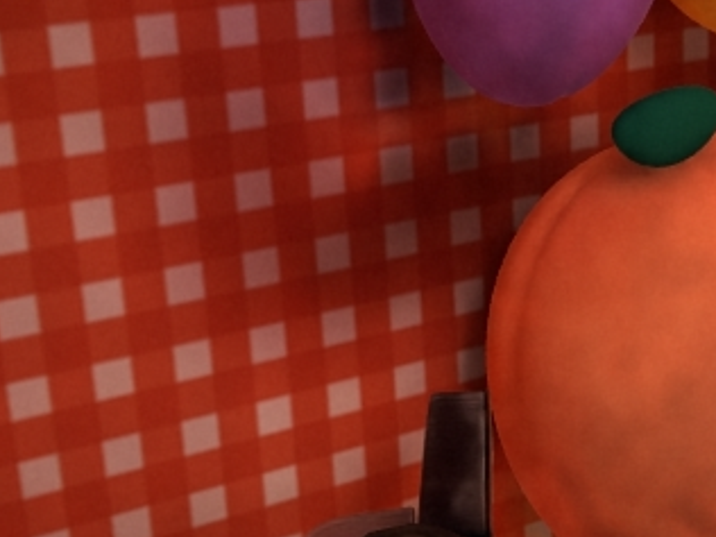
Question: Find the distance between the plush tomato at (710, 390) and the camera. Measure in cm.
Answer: 16.3

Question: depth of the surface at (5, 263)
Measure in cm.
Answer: 16.8

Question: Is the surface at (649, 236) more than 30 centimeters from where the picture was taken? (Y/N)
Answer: N.

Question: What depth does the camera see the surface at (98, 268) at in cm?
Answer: 17.4

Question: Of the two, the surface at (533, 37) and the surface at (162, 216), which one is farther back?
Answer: surface at (162, 216)

